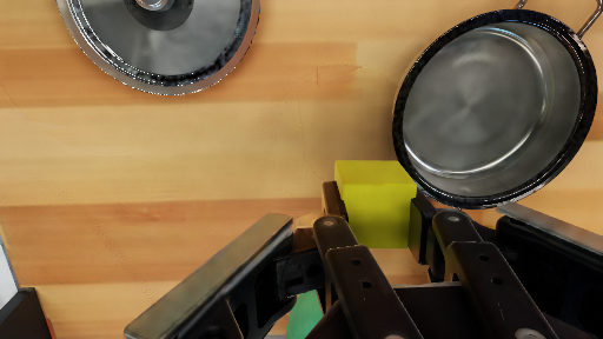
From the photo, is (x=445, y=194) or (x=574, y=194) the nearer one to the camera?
(x=445, y=194)

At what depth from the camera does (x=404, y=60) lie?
0.20 metres

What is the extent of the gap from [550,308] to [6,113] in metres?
0.27

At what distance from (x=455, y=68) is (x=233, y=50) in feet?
0.39

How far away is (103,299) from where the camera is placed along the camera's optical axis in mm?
255

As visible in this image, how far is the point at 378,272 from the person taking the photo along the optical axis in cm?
8.9

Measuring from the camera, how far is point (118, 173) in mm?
221

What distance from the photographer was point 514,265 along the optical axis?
0.381ft

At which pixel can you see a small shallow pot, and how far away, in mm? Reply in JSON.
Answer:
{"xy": [523, 78], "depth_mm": 204}

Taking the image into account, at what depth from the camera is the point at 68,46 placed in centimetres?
19.4

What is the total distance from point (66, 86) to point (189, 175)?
81 mm

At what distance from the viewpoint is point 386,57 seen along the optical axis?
0.20 m

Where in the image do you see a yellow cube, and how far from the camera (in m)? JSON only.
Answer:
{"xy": [378, 195], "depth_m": 0.144}

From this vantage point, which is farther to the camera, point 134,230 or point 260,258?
point 134,230

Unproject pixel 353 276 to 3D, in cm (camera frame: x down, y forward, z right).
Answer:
(2.6, 8.9, 1.3)

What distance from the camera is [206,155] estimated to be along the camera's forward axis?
21.8 cm

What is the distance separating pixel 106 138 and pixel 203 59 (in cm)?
7.4

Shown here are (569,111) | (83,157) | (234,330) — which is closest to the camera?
(234,330)

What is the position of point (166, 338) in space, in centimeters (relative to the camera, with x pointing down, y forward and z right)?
(3.4, 7.5, -2.7)
